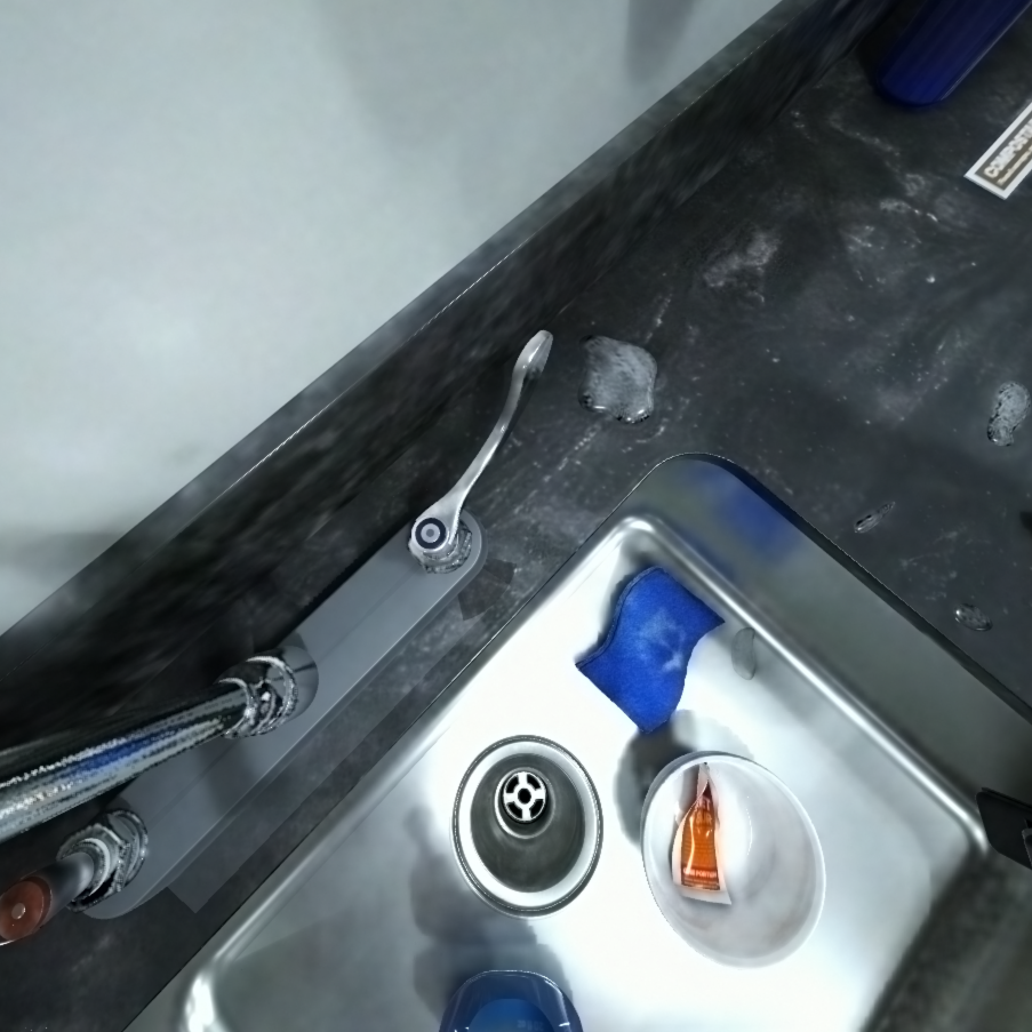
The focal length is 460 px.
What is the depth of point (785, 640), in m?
0.388
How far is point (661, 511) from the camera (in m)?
0.415
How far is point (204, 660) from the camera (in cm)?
26.1
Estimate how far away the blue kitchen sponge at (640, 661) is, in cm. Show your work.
True size: about 10.9 cm
Edges: (614, 703), (688, 590)
Size in the image = sqrt((688 - 614)^2 + (703 - 590)^2) = 135 px
Depth = focal length * true size / size in the image = 460 * 10.9 / 135 = 37.1 cm
